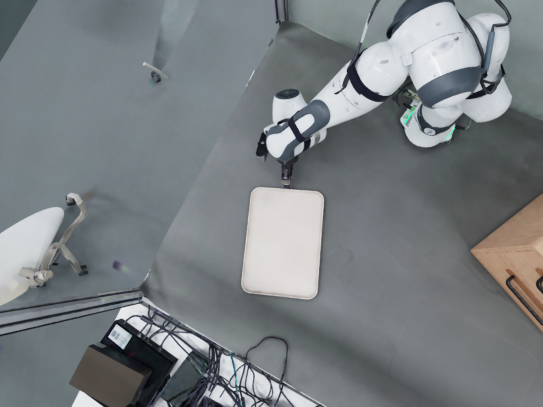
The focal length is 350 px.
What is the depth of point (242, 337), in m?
1.209
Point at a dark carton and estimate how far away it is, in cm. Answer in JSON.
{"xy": [107, 370], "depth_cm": 113.1}
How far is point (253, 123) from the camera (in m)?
1.342
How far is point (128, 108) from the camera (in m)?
2.224
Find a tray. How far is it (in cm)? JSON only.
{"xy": [297, 227], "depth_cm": 125.2}
